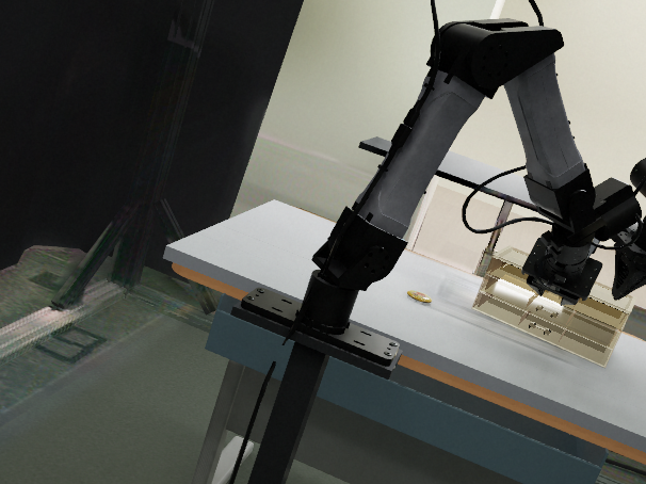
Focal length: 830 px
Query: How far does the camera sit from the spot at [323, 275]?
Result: about 1001 millimeters
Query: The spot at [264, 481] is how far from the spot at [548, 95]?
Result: about 606 millimeters
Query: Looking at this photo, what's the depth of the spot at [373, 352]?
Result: about 989 millimeters
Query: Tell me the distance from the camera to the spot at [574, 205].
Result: about 1076 millimeters
